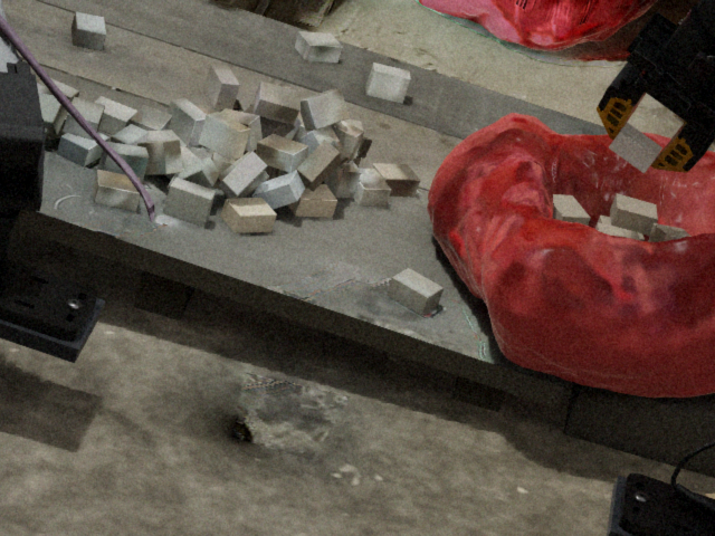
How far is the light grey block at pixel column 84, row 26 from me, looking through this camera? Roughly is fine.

2.4 meters.

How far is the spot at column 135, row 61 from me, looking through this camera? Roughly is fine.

2.4 meters.

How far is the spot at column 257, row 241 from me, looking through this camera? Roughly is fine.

2.2 meters.

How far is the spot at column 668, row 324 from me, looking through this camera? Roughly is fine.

2.1 meters.

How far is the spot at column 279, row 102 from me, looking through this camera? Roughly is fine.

2.2 meters.

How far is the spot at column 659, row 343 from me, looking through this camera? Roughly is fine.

2.1 meters.

